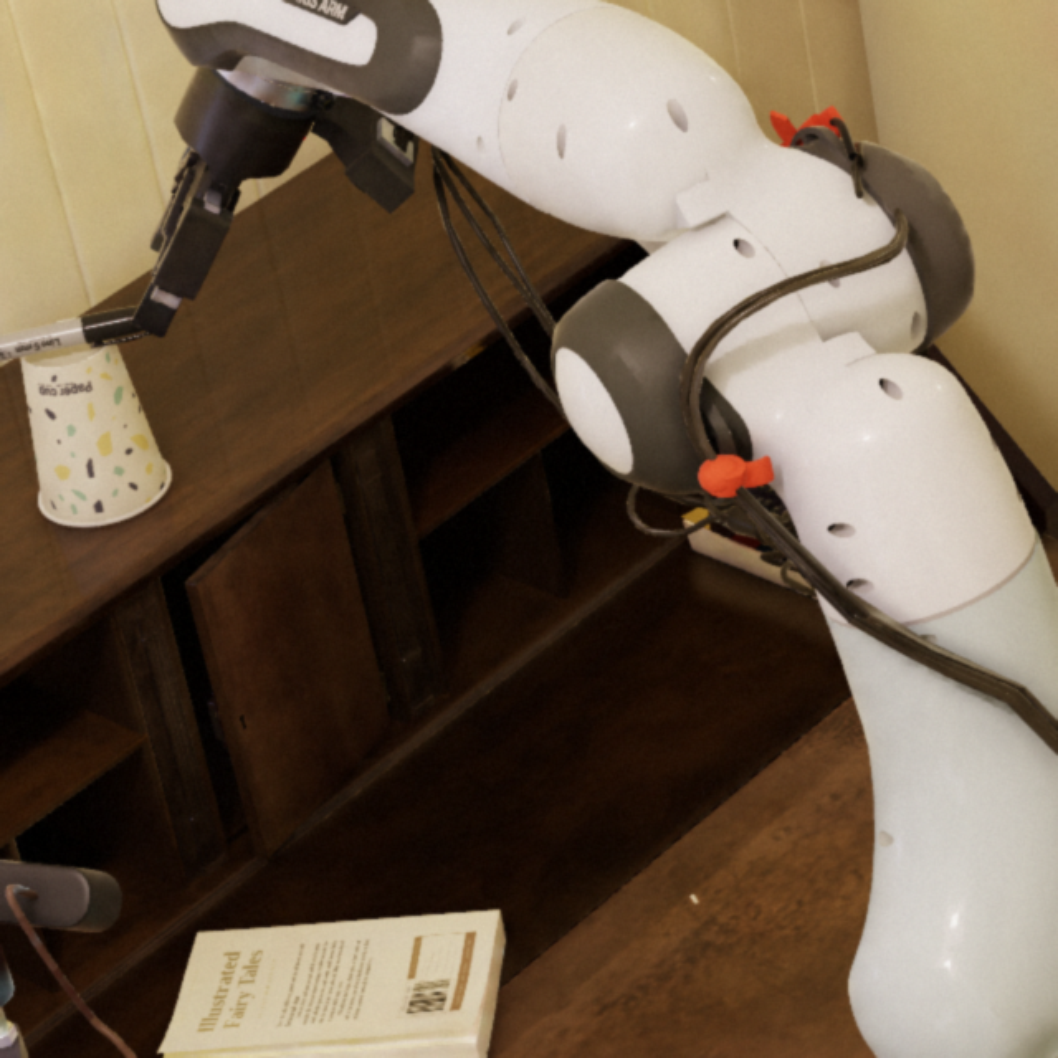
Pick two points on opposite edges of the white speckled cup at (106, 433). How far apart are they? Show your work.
Actual size ≈ 7.3 cm
Opposite edges: (33, 442), (148, 428)
Size in the image = √((148 − 33)² + (442 − 428)²) = 116 px
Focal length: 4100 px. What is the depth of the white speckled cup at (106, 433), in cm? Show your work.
Depth = focal length × actual size ÷ size in the image = 4100 × 7.3 ÷ 116 = 258.0 cm
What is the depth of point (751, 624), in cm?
283.2
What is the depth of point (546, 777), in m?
2.727
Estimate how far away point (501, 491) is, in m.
2.873
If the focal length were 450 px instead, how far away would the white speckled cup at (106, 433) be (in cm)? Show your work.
Depth = focal length × actual size ÷ size in the image = 450 × 7.3 ÷ 116 = 28.3 cm
